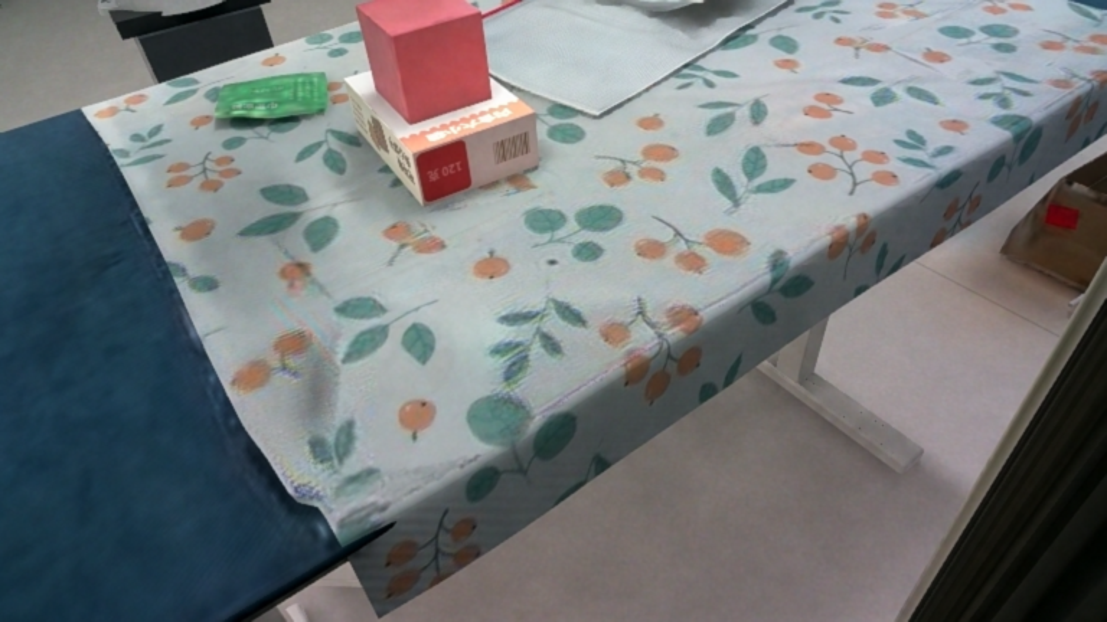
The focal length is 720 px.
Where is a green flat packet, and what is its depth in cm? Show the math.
Position in the image: (284, 102)
Edges: (217, 103), (327, 90)
Size in the image = √((327 − 217)² + (103 − 90)²) = 111 px
Physical size ≈ 9.7 cm
Distance from the camera = focal length × physical size ÷ size in the image = 720 × 9.7 ÷ 111 = 62.9 cm
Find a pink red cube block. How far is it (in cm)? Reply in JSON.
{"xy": [405, 66], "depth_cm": 50.0}
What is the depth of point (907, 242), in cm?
54.2
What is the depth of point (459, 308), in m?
0.447
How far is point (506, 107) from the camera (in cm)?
53.9
